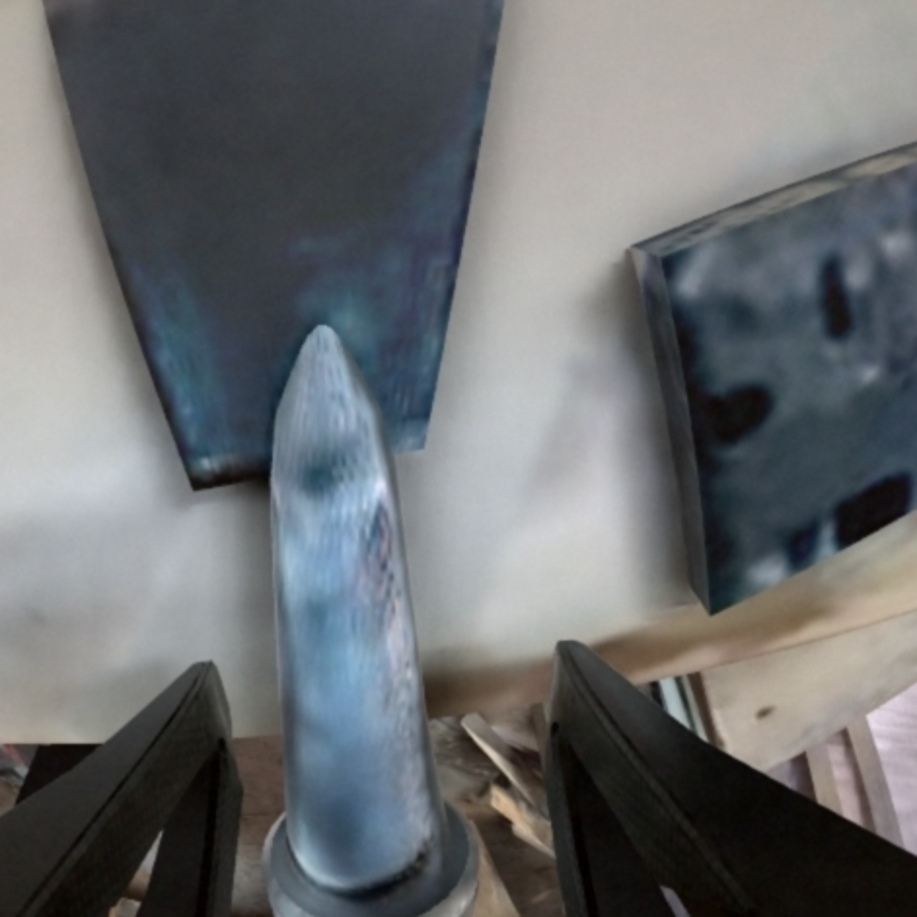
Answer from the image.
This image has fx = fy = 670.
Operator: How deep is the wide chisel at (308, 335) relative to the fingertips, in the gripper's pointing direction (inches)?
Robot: 0.4
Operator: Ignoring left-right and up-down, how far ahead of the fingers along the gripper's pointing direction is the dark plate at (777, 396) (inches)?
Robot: 0.4
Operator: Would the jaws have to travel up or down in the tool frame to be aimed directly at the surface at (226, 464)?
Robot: up
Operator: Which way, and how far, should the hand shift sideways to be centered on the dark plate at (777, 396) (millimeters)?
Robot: 58 right
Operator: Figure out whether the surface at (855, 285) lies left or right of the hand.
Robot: right
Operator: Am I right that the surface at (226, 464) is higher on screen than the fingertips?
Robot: yes
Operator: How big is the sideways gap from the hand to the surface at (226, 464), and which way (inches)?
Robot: 0.8 left
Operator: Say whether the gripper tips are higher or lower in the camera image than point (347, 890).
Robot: higher
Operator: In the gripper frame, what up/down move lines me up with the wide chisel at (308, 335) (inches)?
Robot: 2.0 up
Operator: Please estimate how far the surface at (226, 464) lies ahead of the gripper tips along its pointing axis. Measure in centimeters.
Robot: 0.9
